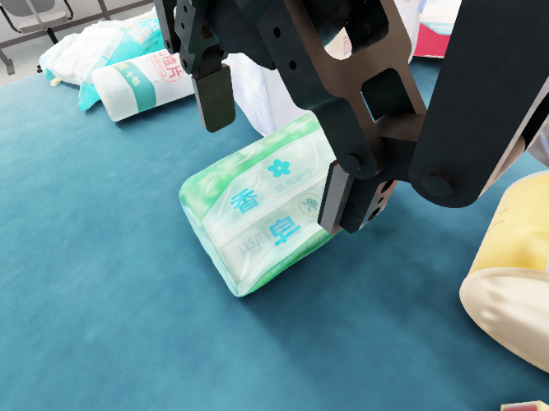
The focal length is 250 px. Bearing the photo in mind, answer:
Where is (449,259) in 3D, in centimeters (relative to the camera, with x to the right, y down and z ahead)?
(9.0, 2.5, 17.6)

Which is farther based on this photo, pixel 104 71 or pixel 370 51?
pixel 104 71

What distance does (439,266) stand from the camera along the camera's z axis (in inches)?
6.81

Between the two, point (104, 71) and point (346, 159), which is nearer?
point (346, 159)

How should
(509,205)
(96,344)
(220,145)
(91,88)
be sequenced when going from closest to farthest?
(96,344)
(509,205)
(220,145)
(91,88)

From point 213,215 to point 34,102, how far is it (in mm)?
393

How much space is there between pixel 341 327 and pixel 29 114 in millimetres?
430

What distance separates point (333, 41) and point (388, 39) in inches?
6.60

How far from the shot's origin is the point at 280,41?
0.193ft

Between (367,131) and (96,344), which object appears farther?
(96,344)

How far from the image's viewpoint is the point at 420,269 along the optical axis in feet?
0.562

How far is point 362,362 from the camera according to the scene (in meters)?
0.143

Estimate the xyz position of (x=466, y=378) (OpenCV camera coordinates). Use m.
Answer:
(0.074, 0.068, 0.144)

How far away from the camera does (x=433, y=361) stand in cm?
14.6

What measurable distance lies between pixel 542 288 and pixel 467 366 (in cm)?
4.9

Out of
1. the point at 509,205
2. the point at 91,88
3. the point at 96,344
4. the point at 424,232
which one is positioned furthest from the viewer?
the point at 91,88

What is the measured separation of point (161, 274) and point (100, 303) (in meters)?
0.039

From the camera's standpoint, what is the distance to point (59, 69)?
285 mm

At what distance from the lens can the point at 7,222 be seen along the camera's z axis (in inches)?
6.57

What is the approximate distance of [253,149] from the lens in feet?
0.559

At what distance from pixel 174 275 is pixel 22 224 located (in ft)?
0.474

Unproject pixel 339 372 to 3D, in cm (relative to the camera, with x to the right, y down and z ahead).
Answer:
(2.3, 7.2, 13.9)

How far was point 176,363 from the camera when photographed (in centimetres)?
13.2
